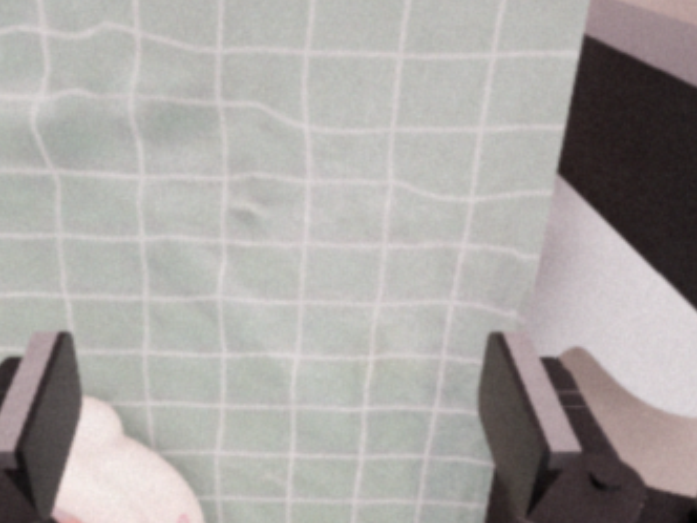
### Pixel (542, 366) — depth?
Roughly 15.5 cm

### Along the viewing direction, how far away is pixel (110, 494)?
Roughly 48.6 cm

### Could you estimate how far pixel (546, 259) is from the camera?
Roughly 112.9 cm

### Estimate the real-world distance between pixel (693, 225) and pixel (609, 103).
Roughly 18.7 cm

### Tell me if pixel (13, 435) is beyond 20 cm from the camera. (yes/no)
No

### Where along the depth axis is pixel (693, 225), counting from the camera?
Roughly 60.5 cm

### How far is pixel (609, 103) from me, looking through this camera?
Roughly 75.3 cm

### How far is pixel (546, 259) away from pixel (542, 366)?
Roughly 100.1 cm

